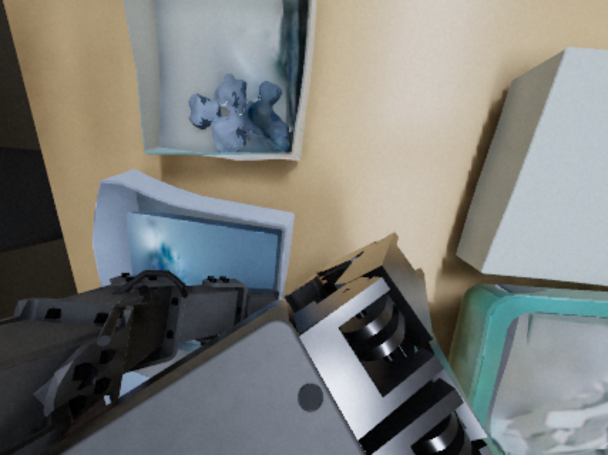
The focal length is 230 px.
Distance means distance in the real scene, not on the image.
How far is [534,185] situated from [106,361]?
0.228 m

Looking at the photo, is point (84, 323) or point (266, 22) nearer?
point (84, 323)

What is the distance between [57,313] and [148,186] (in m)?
0.100

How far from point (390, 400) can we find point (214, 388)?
0.127 ft

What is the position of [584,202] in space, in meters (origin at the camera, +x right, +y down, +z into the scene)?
(0.174, -0.015, 0.148)

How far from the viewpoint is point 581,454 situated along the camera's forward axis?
0.197 metres

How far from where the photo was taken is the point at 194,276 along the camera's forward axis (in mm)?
165

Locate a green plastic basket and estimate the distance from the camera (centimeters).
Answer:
(476, 340), 18.6 centimeters

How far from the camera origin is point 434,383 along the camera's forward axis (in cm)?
5.7

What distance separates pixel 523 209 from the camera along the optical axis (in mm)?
153

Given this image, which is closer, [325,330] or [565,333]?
[325,330]

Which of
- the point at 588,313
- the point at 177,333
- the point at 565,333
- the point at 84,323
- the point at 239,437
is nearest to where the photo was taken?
the point at 239,437

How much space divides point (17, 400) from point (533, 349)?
0.859ft

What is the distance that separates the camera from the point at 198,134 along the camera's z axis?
20.3 cm

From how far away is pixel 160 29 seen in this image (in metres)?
0.184

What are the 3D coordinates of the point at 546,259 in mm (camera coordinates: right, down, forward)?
(162, 22, 159)

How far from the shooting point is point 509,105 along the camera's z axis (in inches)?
6.66

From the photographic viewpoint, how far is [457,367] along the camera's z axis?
0.209m
